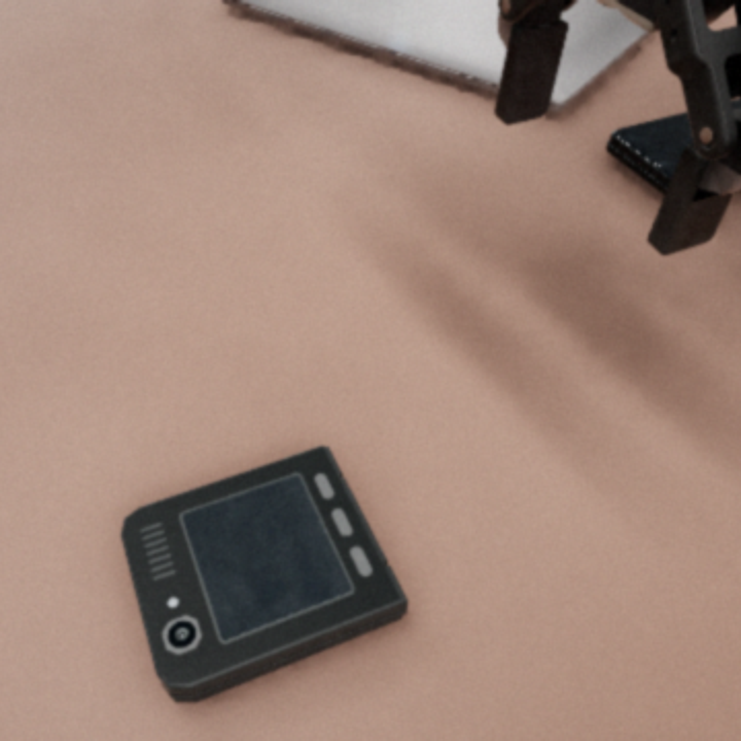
distance camera to the small black gadget at (x=215, y=565) = 268 millimeters
width (the small black gadget at (x=215, y=565)) = 83 millimeters
